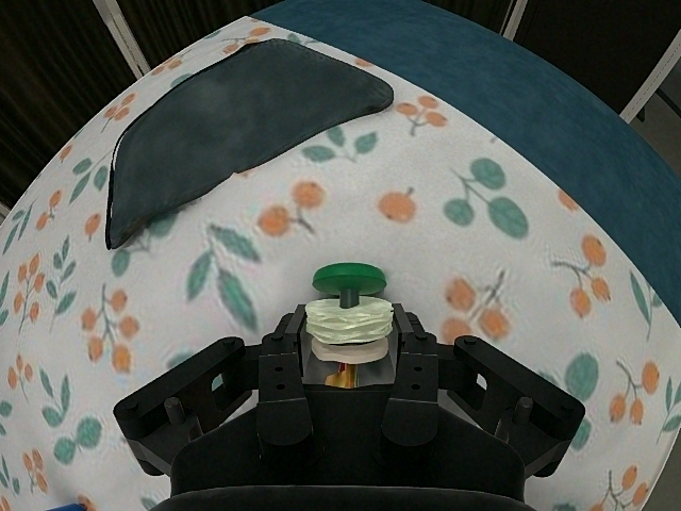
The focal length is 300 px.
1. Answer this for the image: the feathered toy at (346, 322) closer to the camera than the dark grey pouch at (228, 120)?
Yes.
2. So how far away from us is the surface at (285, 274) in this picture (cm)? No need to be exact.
18 centimetres.
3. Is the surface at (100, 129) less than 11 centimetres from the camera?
No.
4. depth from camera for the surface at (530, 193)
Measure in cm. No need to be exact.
19 centimetres.
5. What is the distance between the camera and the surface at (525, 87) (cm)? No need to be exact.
25 centimetres.
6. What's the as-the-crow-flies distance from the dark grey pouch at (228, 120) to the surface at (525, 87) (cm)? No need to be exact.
30 centimetres.
